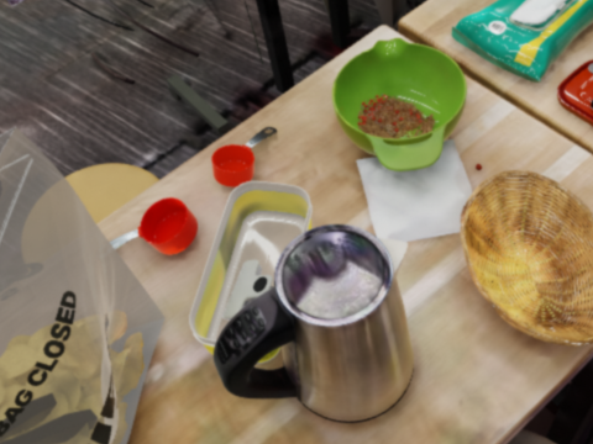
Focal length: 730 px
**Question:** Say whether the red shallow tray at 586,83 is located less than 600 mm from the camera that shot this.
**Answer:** no

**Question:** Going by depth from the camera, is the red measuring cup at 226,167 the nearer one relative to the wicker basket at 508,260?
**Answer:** no

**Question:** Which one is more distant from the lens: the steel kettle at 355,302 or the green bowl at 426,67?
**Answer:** I'd go with the green bowl.

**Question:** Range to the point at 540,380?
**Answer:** Maybe 854 mm.

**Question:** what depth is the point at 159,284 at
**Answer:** Somewhere near 996 mm.

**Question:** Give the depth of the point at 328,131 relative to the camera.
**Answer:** Approximately 1109 mm.

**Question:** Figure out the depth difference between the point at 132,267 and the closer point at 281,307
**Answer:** It's 301 mm farther away.

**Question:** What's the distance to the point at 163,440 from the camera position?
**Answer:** The point at 163,440 sits about 872 mm away.

